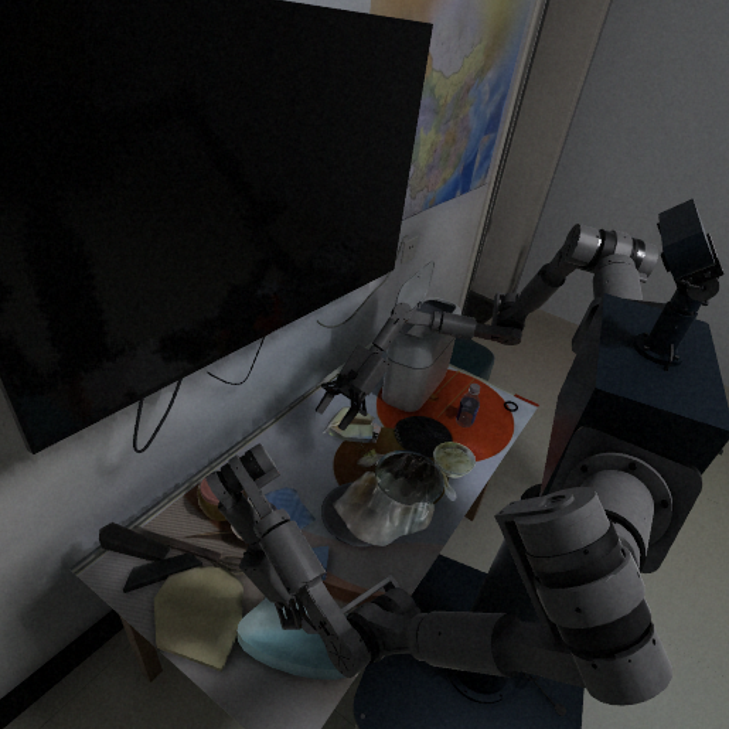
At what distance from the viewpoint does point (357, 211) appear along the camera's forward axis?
4.470 ft

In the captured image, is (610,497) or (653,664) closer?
(653,664)

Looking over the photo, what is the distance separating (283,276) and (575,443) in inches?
31.60

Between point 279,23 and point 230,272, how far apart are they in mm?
435

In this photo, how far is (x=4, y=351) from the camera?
76.4cm

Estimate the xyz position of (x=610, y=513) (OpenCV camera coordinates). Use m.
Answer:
(0.236, 0.142, 0.487)

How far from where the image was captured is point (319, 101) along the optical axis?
1079mm

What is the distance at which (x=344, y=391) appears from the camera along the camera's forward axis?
1289mm

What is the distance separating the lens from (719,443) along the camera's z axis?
597mm

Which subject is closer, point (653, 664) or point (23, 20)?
point (653, 664)

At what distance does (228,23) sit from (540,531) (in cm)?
85.6

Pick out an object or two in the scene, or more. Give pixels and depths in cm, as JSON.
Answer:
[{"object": "dark grey block", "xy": [156, 551], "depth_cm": 112.1}, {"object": "pale yellow-green cloth", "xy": [187, 623], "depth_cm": 101.4}, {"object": "dark grey plate", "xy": [334, 524], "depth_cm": 124.0}]

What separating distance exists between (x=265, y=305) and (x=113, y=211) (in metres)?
0.433

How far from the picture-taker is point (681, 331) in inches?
26.14

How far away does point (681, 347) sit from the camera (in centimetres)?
72.2

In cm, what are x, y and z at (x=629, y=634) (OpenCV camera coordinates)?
(21.0, 21.5, 39.9)

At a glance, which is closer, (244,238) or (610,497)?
(610,497)

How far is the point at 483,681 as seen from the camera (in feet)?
3.903
